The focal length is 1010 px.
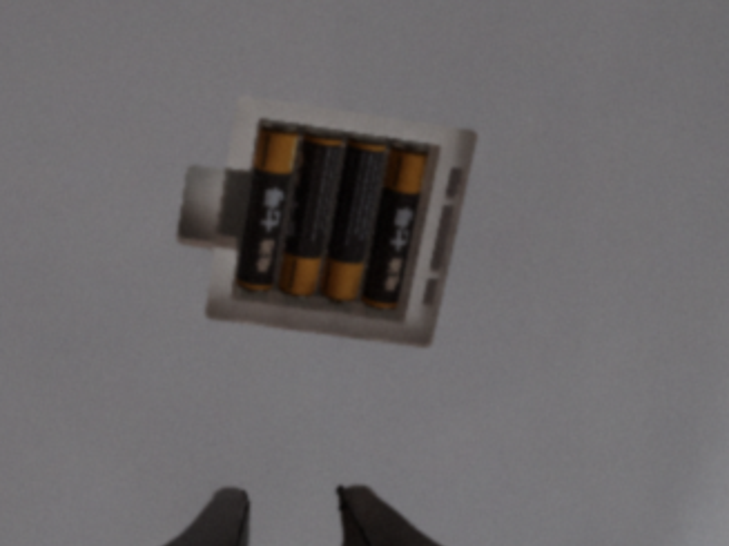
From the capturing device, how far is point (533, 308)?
0.890 ft

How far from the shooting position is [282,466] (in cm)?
27.7

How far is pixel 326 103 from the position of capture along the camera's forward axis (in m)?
0.246

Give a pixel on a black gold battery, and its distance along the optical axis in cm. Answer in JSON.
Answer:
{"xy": [377, 270], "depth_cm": 26.7}

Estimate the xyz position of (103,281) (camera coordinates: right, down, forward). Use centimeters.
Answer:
(-6.7, 0.2, 25.4)

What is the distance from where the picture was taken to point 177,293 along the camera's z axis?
257 millimetres

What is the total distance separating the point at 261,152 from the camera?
254 mm

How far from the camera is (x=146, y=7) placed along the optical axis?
233 mm

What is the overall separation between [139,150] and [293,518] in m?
0.111

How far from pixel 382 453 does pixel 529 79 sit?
107 millimetres

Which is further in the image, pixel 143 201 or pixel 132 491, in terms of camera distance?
pixel 132 491

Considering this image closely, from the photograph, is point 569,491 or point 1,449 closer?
point 1,449

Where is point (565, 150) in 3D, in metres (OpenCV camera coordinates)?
(0.050, -0.031, 0.258)

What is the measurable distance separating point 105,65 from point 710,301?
6.61 inches

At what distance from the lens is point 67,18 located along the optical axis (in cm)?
23.2

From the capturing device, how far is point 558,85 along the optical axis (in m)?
0.253

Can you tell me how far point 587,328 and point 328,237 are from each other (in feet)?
0.238
